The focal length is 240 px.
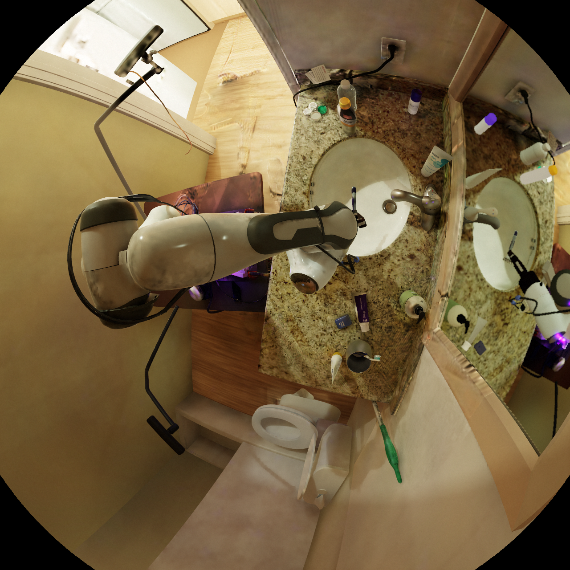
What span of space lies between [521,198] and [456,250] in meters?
0.30

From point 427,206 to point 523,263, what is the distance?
16.05 inches

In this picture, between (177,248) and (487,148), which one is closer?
(177,248)

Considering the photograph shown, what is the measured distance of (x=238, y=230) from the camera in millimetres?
329

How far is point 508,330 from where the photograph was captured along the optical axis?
25.4 cm

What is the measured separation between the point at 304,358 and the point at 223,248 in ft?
2.12

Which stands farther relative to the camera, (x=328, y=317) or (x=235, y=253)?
(x=328, y=317)

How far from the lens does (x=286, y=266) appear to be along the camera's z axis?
2.686 ft

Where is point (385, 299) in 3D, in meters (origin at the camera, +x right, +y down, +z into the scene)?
(0.334, 0.048, 0.736)

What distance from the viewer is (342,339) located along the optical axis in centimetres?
80.1

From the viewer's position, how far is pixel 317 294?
80.2 cm

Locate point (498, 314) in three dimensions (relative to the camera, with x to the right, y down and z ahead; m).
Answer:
(0.374, 0.052, 0.292)

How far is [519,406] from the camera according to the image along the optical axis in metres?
0.17

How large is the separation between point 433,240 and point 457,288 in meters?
0.24

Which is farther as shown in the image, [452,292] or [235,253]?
[452,292]

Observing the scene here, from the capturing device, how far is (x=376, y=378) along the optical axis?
784mm

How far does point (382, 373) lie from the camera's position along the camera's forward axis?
2.541ft
